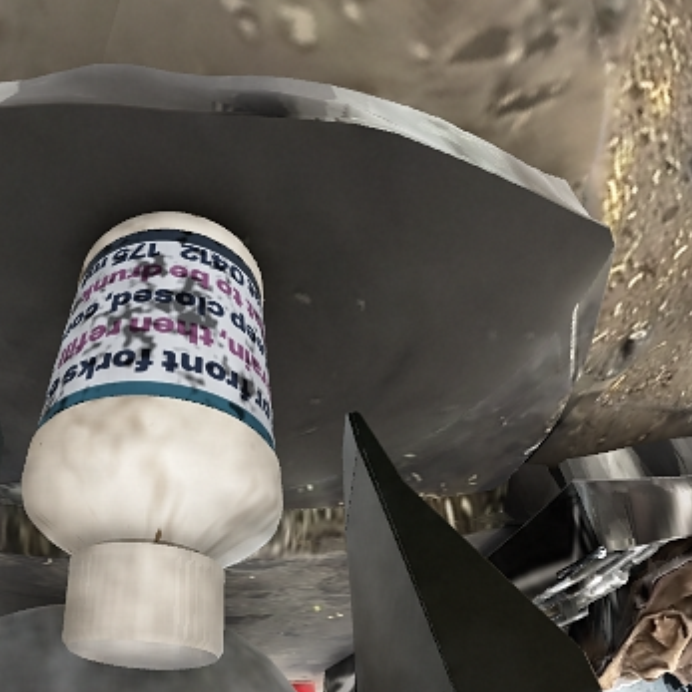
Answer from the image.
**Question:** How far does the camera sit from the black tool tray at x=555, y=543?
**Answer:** Somewhere near 0.245 m.

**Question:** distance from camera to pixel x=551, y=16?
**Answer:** 0.155 m, roughly.

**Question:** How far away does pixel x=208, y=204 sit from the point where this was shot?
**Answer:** Roughly 0.140 m from the viewpoint.

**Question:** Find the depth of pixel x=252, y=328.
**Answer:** Somewhere near 0.125 m.

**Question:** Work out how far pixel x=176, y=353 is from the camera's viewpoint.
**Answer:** 0.100 m, roughly.

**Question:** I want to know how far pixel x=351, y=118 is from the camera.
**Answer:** Close to 0.133 m.

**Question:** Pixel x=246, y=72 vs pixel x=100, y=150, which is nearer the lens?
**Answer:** Pixel x=100, y=150 is nearer.

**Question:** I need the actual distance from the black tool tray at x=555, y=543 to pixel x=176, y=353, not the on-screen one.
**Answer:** It comes to 0.226 m.

